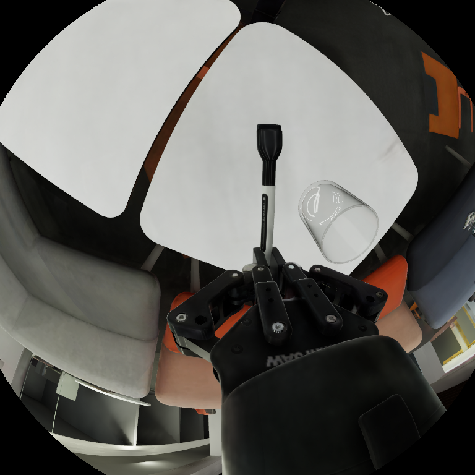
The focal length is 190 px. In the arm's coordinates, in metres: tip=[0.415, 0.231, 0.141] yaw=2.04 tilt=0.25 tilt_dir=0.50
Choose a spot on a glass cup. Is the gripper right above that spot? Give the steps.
Glass cup: pixel (344, 216)
Spot straight below the gripper: (250, 208)
Error right in the image ≈ 0.140 m
Error up in the image ≈ -0.003 m
Image right, in the arm's axes = (cos(yaw), sin(yaw)) = (cos(2.04), sin(2.04)) = (-0.452, 0.892)
Image up, in the arm's axes = (-sin(yaw), cos(yaw)) = (-0.892, -0.452)
Move = error right · image right + error up · image up = 0.140 · (-0.452, 0.892) + (-0.003) · (-0.892, -0.452) = (-0.061, 0.126) m
Target = tip + move = (0.415, 0.231) + (-0.061, 0.126) = (0.354, 0.357) m
Distance to move = √((-0.061)² + 0.126²) = 0.140 m
Lined up (within 0.02 m)? 0.140 ≥ 0.02, so no
